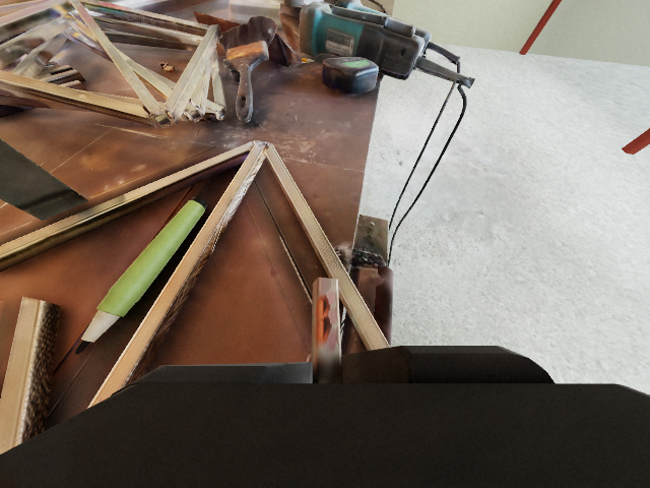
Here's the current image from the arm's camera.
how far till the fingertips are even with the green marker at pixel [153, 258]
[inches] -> 1.9 inches
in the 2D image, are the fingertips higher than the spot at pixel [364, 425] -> Yes
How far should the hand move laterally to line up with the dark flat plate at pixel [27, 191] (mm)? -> 239 millimetres left
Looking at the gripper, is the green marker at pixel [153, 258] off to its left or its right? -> Left
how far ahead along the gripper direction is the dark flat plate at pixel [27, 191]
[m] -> 0.054 metres
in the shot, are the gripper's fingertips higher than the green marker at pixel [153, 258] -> No
